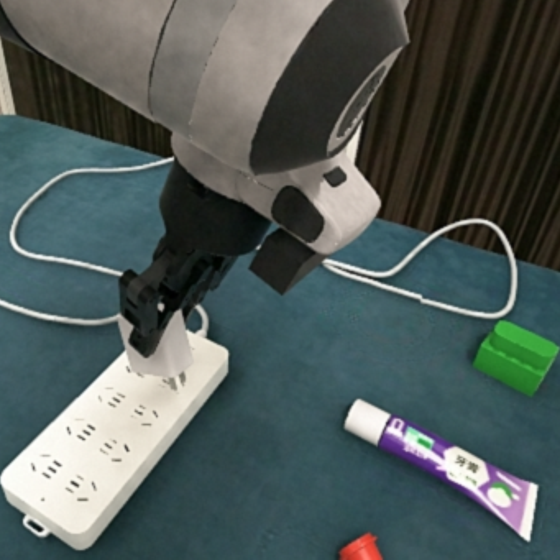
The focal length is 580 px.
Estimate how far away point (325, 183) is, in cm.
32.2
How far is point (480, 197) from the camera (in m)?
1.142
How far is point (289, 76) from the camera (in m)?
0.193
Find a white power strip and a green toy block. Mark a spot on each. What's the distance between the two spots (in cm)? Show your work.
White power strip: at (61, 463), depth ~ 48.6 cm
Green toy block: at (523, 353), depth ~ 57.5 cm
Gap across the image ~ 43.9 cm
Depth gap = 57.5 - 48.6 = 8.9 cm
Straight-line distance = sqrt(gap across the image**2 + depth gap**2) = sqrt(43.9**2 + 8.9**2) = 44.8 cm
